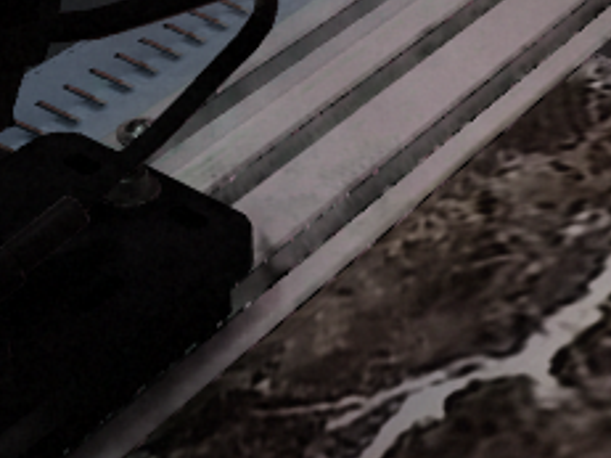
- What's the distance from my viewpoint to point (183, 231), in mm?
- 374 mm.
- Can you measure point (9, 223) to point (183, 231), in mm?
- 42 mm.
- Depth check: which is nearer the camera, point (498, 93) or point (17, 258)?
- Point (17, 258).
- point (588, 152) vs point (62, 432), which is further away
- Point (588, 152).
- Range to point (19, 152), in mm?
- 400 mm.
